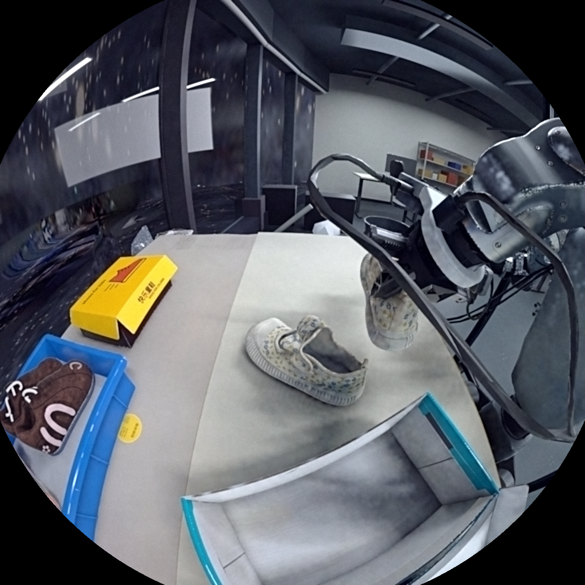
Which of the two, the yellow box at (137,286) or the blue plastic tray at (110,406), is further from the camera?
the yellow box
How far is the point at (115,375) from me, looking through this camera in centimeters?
around 19.9 centimetres
Depth of the floral shoe at (336,370) from the viewer in centimeters?
around 28.5 centimetres
How far is the point at (417,377) from me, looking through this camera in centimeters?
around 28.5 centimetres
